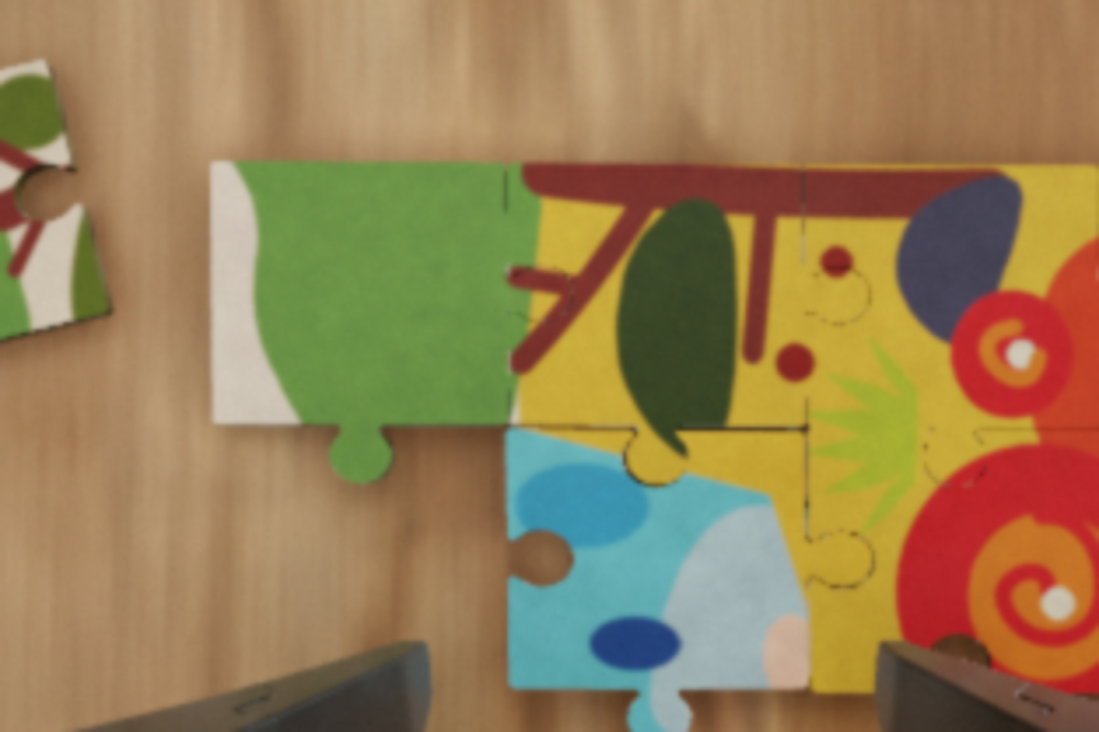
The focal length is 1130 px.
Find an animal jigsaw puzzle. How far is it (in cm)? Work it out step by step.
Pixel: (1020, 380)
Endpoints: (957, 165), (957, 633)
Span in pixels = 633 - 165 = 468 px
Physical span ≈ 9.1 cm
Distance from the camera = focal length × physical span / span in pixels = 1130 × 9.1 / 468 = 22.0 cm
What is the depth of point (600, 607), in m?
0.219
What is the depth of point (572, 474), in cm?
22.0
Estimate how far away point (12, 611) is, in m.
0.223
